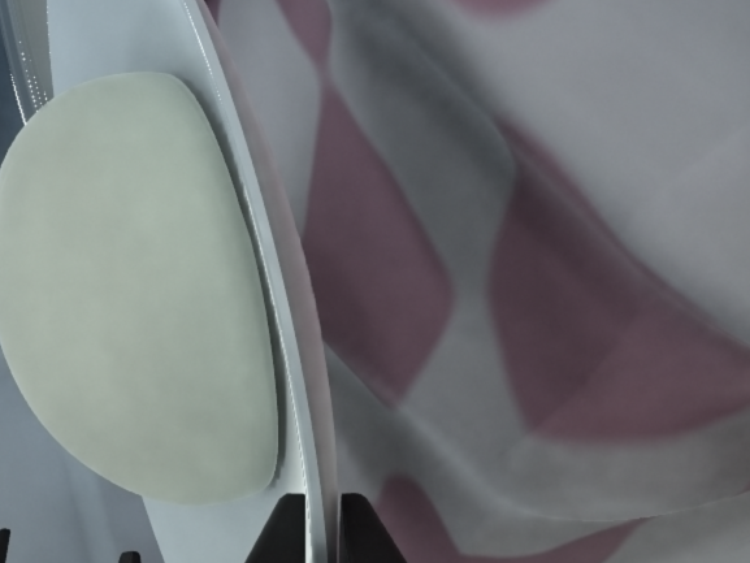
remaining TCP advance to the steamed bun - 2.1 centimeters
side shift to align with the steamed bun - 3.0 centimeters left
EE vertical move in image to aim at the steamed bun - up
